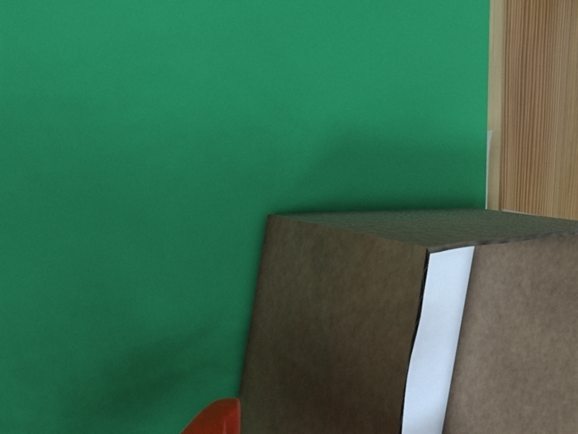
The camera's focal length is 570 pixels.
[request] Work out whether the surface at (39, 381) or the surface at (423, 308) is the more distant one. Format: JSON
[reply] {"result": "surface at (423, 308)"}
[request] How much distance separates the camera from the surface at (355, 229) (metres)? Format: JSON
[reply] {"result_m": 0.146}
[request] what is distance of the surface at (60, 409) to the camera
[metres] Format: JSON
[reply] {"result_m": 0.132}
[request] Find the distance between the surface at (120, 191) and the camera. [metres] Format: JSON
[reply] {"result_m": 0.133}
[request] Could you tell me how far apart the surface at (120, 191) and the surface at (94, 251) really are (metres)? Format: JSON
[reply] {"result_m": 0.015}
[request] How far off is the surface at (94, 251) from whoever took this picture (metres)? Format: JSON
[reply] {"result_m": 0.131}
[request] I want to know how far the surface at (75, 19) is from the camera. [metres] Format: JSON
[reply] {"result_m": 0.119}
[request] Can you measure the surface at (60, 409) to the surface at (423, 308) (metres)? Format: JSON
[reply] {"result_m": 0.141}
